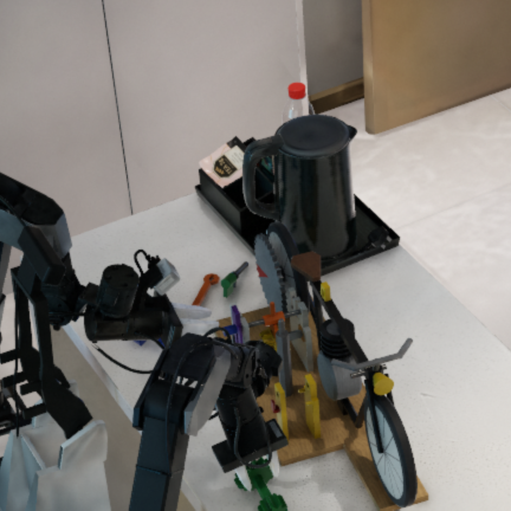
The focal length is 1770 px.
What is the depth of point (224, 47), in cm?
446.5
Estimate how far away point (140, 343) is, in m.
3.025
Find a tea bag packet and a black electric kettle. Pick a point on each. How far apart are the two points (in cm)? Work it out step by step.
Tea bag packet: at (227, 157), depth: about 331.4 cm
Black electric kettle: at (324, 180), depth: about 305.3 cm
Difference in the image plane: about 18.3 cm
Depth difference = 331.4 - 305.3 = 26.1 cm
Distance = sqrt(difference in the image plane^2 + depth difference^2) = sqrt(18.3^2 + 26.1^2) = 31.9 cm
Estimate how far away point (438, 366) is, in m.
2.945
